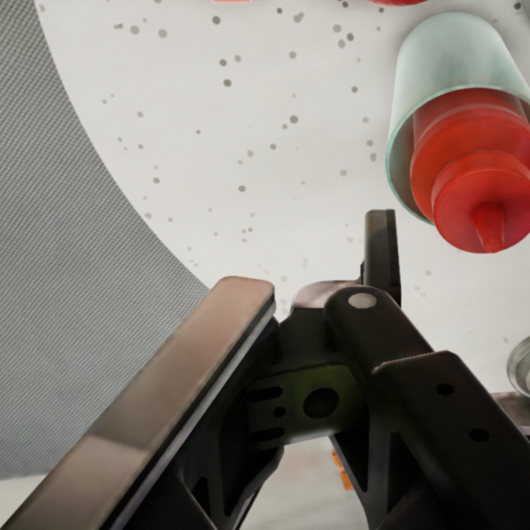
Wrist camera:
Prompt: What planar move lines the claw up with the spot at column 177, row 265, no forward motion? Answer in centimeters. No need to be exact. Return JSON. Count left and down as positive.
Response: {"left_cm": 15, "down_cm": 14}

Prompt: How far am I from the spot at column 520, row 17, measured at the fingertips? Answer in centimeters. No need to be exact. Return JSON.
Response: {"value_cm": 12}

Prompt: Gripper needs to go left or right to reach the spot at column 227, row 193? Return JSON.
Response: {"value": "left"}

